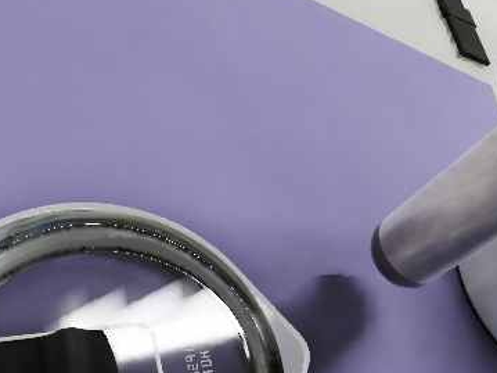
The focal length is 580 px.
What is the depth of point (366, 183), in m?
0.23
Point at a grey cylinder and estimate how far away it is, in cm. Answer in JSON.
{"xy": [429, 230], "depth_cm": 15.8}
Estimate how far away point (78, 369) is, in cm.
12.4
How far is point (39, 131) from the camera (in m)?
0.16
